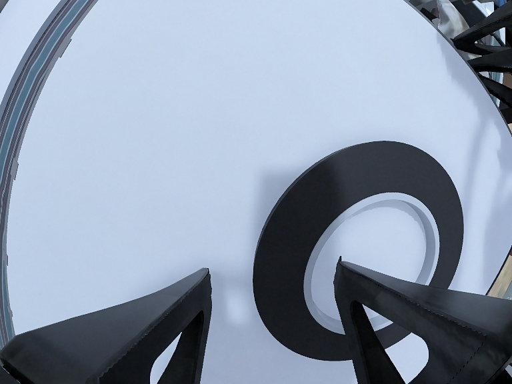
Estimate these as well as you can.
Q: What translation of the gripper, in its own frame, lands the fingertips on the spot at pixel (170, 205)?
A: Using the gripper's own axes, the move from the fingertips to the spot at pixel (170, 205) is 4.6 cm left, 2.6 cm up and 1.6 cm forward.
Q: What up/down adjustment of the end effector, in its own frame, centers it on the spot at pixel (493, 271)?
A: The TCP, moving up or down in gripper coordinates to center on the spot at pixel (493, 271), needs to go 3.2 cm down.
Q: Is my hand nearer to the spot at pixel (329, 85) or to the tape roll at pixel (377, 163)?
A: Comparing the spot at pixel (329, 85) with the tape roll, the fingertips are nearer to the tape roll.
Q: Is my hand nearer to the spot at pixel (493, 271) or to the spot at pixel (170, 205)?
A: Comparing the spot at pixel (493, 271) with the spot at pixel (170, 205), the fingertips are nearer to the spot at pixel (170, 205).
